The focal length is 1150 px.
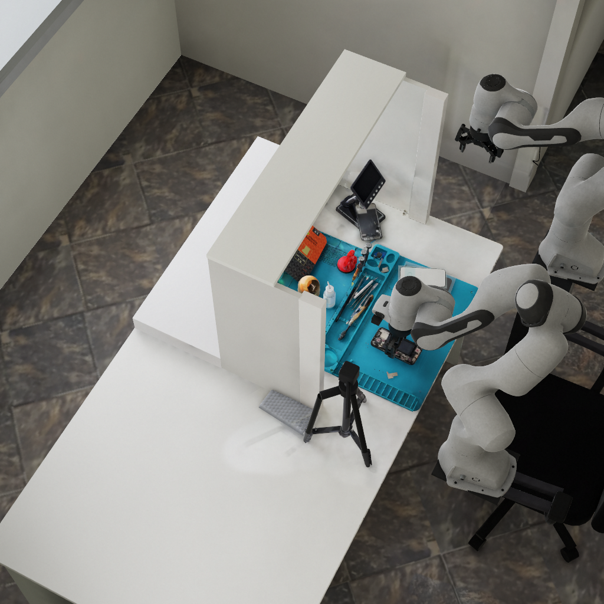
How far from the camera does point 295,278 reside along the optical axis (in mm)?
3605

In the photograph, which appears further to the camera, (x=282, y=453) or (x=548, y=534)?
(x=548, y=534)

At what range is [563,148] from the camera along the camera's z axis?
16.185 ft

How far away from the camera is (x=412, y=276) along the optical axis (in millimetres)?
3207

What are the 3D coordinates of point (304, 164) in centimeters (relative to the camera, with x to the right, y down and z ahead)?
(0.6, -36.8, 309.8)

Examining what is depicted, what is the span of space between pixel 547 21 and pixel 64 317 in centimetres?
211.7

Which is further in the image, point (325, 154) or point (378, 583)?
point (378, 583)

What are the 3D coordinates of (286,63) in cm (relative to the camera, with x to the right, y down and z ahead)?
(-6.4, -101.6, 491.1)

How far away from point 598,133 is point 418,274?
77.4cm

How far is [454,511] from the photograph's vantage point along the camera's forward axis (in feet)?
13.378

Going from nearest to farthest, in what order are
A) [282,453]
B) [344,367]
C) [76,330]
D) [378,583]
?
1. [344,367]
2. [282,453]
3. [378,583]
4. [76,330]

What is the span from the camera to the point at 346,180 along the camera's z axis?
3794mm

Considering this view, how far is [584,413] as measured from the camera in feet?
12.330

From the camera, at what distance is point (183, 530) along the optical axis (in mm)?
3205

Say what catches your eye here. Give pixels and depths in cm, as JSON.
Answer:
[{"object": "black tripod", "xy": [351, 382], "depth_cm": 299.7}, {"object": "phone screen", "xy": [372, 220], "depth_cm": 374.0}, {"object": "black microscope", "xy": [371, 179], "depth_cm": 361.0}, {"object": "grey bumpy slab", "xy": [294, 422], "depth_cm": 335.8}]

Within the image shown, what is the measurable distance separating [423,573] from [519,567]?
33.1 cm

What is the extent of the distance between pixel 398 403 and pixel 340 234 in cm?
63.1

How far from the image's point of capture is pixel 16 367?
4382 millimetres
